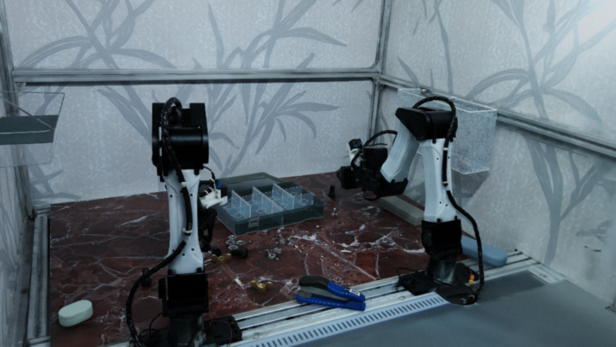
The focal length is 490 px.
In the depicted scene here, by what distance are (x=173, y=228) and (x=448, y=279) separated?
661 mm

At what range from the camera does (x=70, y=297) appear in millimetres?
1036

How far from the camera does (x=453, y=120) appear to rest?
1.124 m

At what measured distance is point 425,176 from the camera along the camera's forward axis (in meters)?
1.162

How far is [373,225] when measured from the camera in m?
1.456

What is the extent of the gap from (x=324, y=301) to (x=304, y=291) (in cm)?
4.9

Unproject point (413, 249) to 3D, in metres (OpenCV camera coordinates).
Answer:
(0.288, 0.208, 1.330)

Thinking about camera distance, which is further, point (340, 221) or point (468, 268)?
point (340, 221)

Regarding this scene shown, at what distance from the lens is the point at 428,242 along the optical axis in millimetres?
1136

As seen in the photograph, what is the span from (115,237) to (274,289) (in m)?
0.482

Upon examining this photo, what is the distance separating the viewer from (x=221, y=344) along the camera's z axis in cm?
92.1

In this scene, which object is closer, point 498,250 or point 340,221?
point 498,250

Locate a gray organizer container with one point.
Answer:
(256,202)

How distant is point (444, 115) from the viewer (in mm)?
1129

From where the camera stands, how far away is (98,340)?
92.1 centimetres

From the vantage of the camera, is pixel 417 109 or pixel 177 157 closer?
pixel 177 157

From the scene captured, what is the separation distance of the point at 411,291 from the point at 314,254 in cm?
27.4

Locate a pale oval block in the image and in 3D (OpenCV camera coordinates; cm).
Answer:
[65,316], at (-46.7, 27.5, 93.9)

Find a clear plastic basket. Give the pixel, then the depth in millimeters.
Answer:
(33, 150), 802 millimeters

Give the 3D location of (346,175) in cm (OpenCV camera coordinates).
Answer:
(11.4, 0.6, 145.2)
